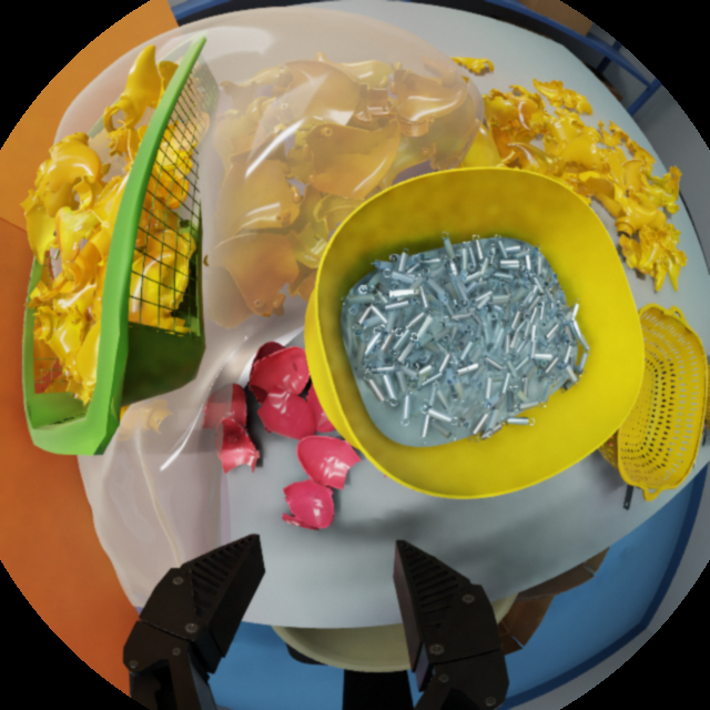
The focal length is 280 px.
The camera is separated from the red shell fragment located at x=246, y=450 by 21 centimeters.
Measured point to point, the small metal cylinders located at x=444, y=351 and the green basket located at x=166, y=358 are 16 centimeters apart.
Subtracting the depth of the green basket located at x=166, y=358 from that of the yellow mesh basket located at x=672, y=320 gives 4 centimeters.
